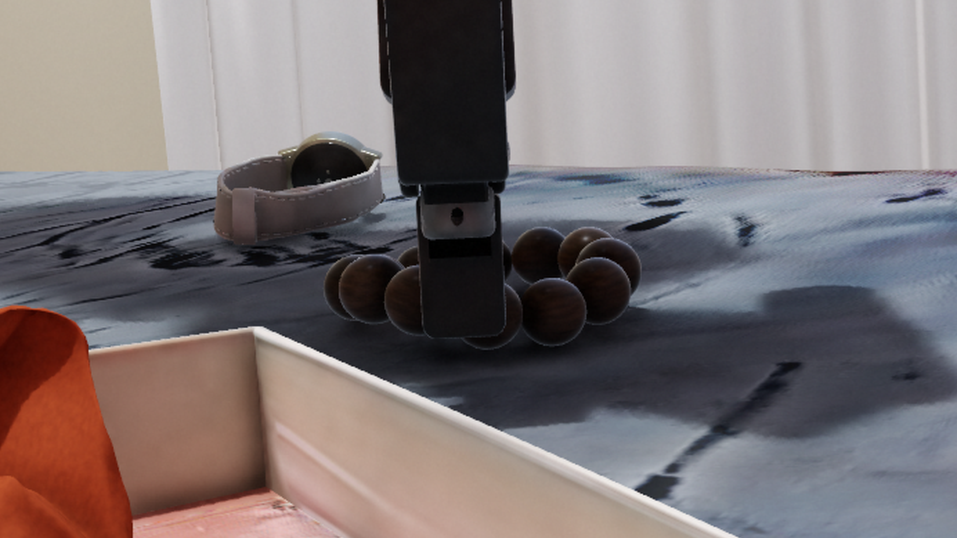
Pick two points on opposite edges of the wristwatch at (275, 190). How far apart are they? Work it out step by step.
Actual size ≈ 7.3 cm
Opposite edges: (215, 204), (380, 167)
Size in pixels = √((380 - 215)² + (204 - 167)²) = 169 px
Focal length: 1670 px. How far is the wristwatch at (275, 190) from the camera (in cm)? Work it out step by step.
Depth = focal length × actual size / size in pixels = 1670 × 7.3 / 169 = 72.1 cm
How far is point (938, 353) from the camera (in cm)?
46.0
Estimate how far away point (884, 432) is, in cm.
39.5
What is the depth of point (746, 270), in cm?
57.4
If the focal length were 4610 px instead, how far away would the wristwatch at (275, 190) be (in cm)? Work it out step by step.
Depth = focal length × actual size / size in pixels = 4610 × 7.3 / 169 = 199.1 cm
